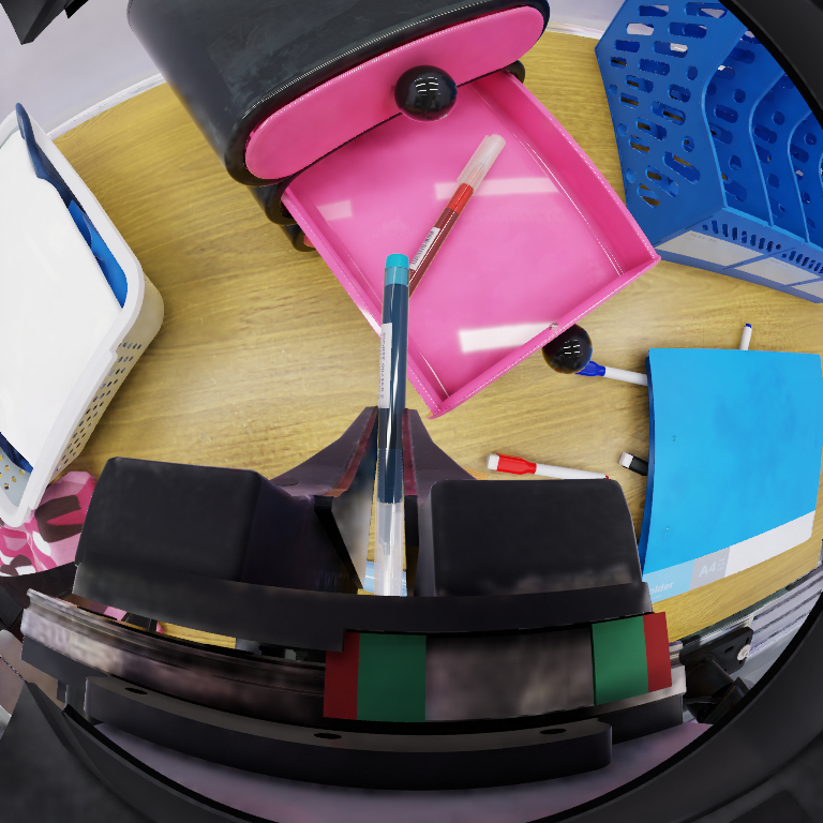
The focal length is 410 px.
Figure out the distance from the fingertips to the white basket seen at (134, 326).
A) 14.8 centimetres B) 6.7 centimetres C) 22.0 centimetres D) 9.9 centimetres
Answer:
C)
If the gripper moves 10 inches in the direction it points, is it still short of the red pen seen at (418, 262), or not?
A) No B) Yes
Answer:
A)
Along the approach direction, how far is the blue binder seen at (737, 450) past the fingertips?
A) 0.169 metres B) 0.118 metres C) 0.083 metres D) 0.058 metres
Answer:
D)
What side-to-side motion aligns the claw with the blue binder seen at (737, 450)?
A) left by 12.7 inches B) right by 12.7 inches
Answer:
B)
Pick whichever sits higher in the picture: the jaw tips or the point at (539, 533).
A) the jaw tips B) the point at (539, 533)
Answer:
A)
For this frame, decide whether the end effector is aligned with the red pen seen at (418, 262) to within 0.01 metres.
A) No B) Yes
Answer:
A)
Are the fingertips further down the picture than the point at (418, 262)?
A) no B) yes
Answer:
B)
